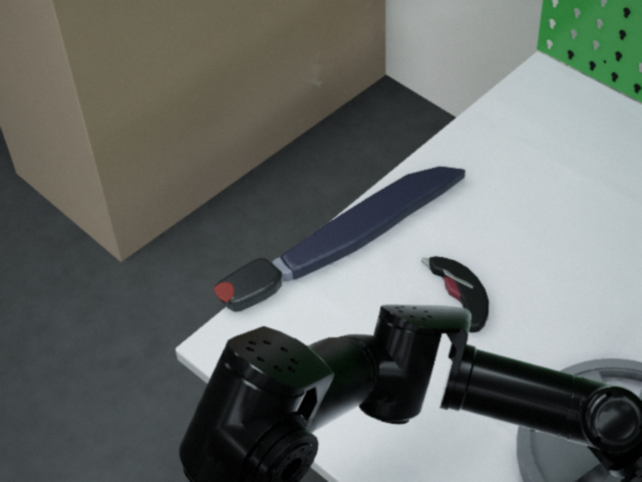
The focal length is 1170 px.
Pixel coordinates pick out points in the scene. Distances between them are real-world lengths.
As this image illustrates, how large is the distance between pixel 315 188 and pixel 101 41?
779mm

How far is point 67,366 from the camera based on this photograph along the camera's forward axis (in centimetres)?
266.8

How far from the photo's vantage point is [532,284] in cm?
184.6

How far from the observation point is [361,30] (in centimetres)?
308.1

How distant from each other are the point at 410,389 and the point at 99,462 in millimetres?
1335

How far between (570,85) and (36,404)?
1349 millimetres

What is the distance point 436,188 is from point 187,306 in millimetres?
989

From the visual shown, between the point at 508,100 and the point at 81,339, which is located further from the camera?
the point at 81,339

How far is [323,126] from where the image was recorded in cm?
315.8

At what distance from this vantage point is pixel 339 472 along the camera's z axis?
1639 mm

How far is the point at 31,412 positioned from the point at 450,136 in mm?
1160

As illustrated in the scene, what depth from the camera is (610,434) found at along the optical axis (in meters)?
1.324

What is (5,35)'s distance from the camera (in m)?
2.565

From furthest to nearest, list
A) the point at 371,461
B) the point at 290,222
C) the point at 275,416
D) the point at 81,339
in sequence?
the point at 290,222 > the point at 81,339 > the point at 371,461 > the point at 275,416

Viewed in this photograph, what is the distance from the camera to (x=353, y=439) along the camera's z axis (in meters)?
1.674

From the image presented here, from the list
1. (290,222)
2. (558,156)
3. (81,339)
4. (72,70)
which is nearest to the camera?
(558,156)

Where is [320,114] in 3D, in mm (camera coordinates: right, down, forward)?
(-1, -340, 3151)

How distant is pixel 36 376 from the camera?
2654 millimetres

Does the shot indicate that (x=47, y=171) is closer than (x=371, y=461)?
No

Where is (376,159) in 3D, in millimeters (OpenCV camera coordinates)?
(146, -215, 3065)

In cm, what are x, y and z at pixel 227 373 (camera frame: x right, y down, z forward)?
(-8.6, 12.0, 106.5)

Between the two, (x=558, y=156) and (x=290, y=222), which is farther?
(x=290, y=222)

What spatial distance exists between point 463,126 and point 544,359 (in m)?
0.520
